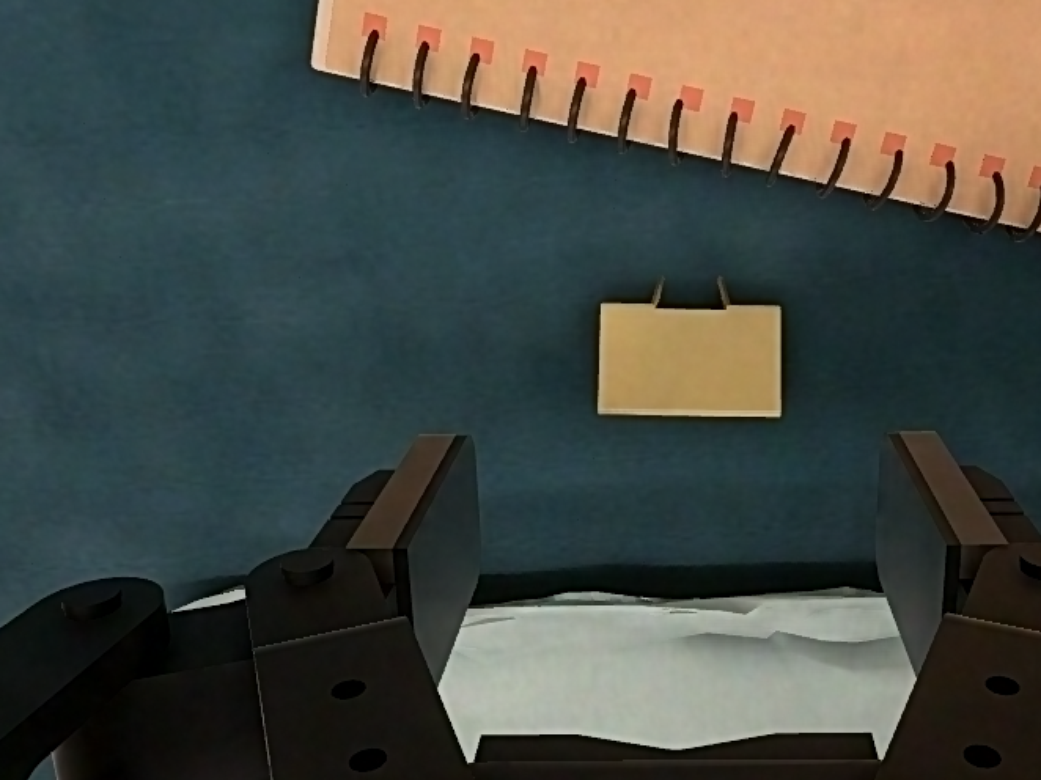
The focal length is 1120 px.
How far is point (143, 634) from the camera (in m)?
0.10
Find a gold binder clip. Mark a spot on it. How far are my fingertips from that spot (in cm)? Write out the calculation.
Where the fingertips would meet: at (678, 506), depth ≈ 15.4 cm
Gold binder clip: at (711, 373), depth ≈ 19.8 cm
Ahead = object depth − fingertip depth = 19.8 − 15.4 = 4.4 cm
Right of the fingertips ≈ 0.6 cm
Down from the fingertips ≈ -1.7 cm
Straight-line distance = √(ahead² + right² + down²) = √(4.4² + 0.6² + (-1.7)²) = 4.8 cm
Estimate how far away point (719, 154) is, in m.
0.18
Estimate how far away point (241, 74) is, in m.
0.19
